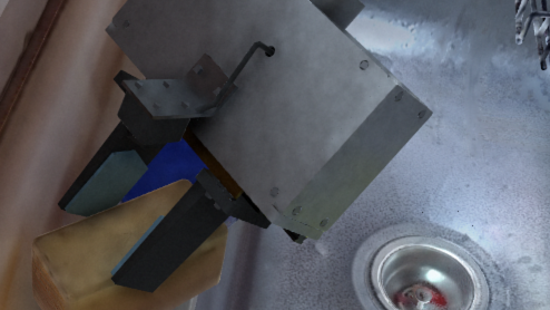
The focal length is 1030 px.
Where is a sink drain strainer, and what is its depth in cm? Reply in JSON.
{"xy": [408, 284], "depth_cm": 84.5}
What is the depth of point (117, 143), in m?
0.512
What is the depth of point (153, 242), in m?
0.487
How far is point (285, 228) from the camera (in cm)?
46.3
